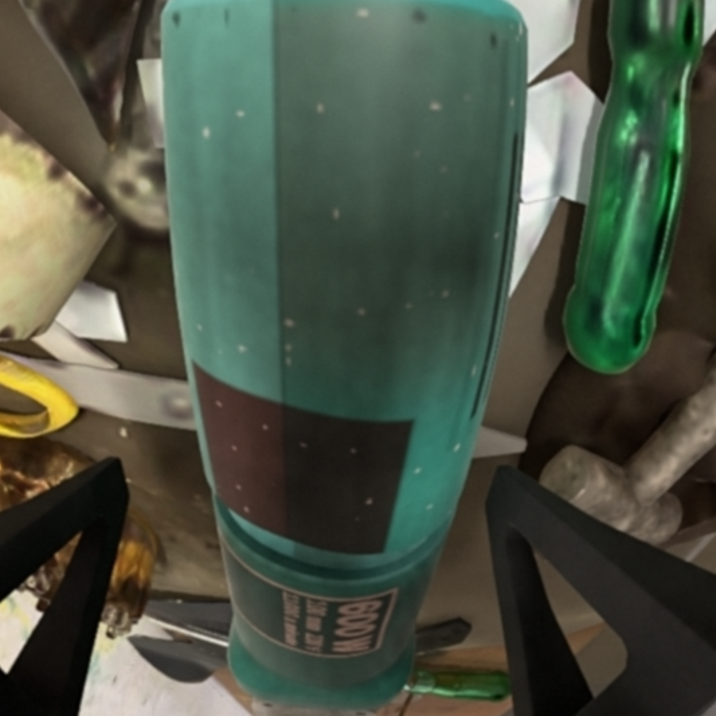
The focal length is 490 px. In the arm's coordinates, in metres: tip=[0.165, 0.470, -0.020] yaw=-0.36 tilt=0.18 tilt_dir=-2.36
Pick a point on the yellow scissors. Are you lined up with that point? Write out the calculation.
Yellow scissors: at (69, 382)
Spot straight below the gripper: (322, 372)
Offset right in the image ≈ -0.092 m
Offset up in the image ≈ -0.019 m
Image right, in the arm's axes = (cos(yaw), sin(yaw)) = (cos(-0.36), sin(-0.36)) = (0.936, -0.352)
Image up, in the arm's axes = (-sin(yaw), cos(yaw)) = (0.352, 0.936)
Move = offset right * image right + offset up * image up = -0.092 * (0.936, -0.352) + (-0.019) * (0.352, 0.936) = (-0.093, 0.015) m
Target = tip + move = (0.165, 0.470) + (-0.093, 0.015) = (0.072, 0.485) m
Distance to move = sqrt((-0.093)^2 + 0.015^2) = 0.094 m
Lined up (within 0.02 m)? 0.094 >= 0.02, so no
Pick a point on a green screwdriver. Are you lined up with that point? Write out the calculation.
Green screwdriver: at (649, 105)
Spot straight below the gripper: (322, 372)
Offset right in the image ≈ 0.068 m
Offset up in the image ≈ 0.090 m
Image right, in the arm's axes = (cos(yaw), sin(yaw)) = (cos(-0.36), sin(-0.36)) = (0.936, -0.352)
Image up, in the arm's axes = (-sin(yaw), cos(yaw)) = (0.352, 0.936)
Move = offset right * image right + offset up * image up = 0.068 * (0.936, -0.352) + 0.090 * (0.352, 0.936) = (0.095, 0.060) m
Target = tip + move = (0.165, 0.470) + (0.095, 0.060) = (0.260, 0.530) m
Distance to move = sqrt(0.095^2 + 0.060^2) = 0.112 m
Lined up (within 0.02 m)? 0.112 >= 0.02, so no
